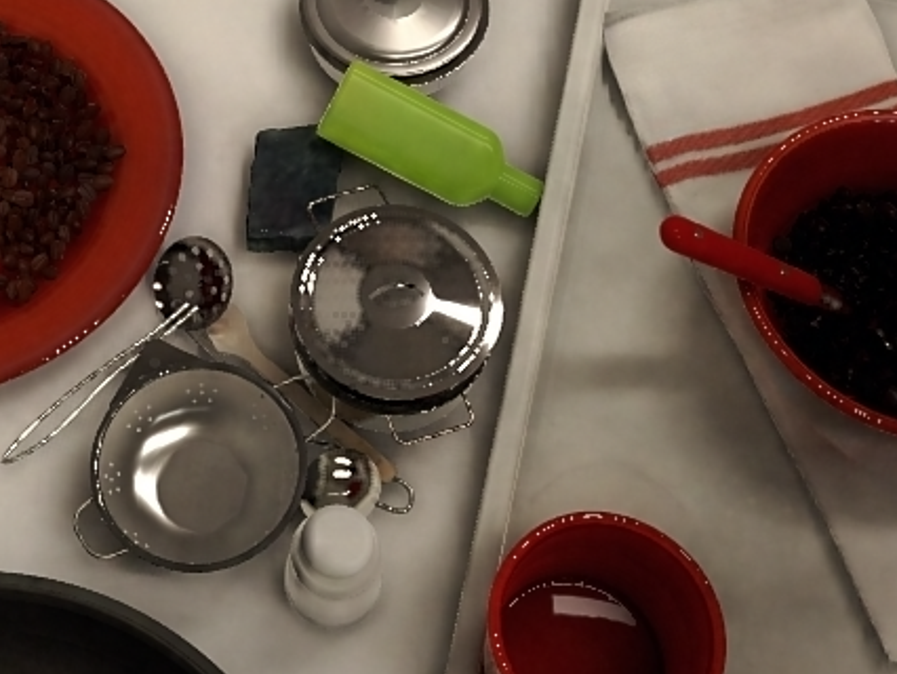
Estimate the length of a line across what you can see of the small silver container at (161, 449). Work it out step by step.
Physical span ≈ 9.5 cm
Edge pixels: (93, 449), (305, 483)
Span in the image = √((305 - 93)² + (483 - 449)²) = 215 px
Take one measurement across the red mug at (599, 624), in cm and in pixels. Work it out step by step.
Physical span ≈ 9.2 cm
Edge pixels: (486, 624), (723, 624)
Span in the image = 723 - 486 = 237 px
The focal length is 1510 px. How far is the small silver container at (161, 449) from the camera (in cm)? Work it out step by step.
Distance = focal length × physical span / span in the image = 1510 × 9.5 / 215 = 66.7 cm
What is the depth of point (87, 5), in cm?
81.2
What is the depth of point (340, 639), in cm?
66.9
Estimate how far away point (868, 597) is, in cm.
66.1
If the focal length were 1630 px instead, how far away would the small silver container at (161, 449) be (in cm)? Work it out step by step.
Distance = focal length × physical span / span in the image = 1630 × 9.5 / 215 = 72.0 cm
